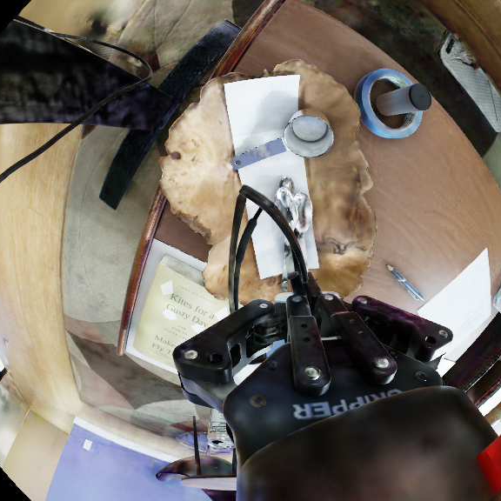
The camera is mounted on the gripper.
[INFO] lateral correction for the long black cable (cm; positive means right): -25.3
[INFO] forward fingertip travel left to the long black cable (cm): 8.7
